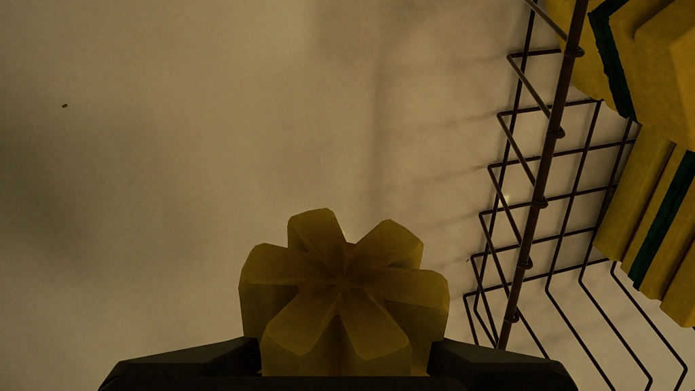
In the wrist camera image, what side-to-side and up-down translation aligns the tool tip with the black wire rack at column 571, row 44?
3.1 inches right and 3.8 inches up
How far should I advance the hand so its fingertips are level with the black wire rack?
1.6 inches
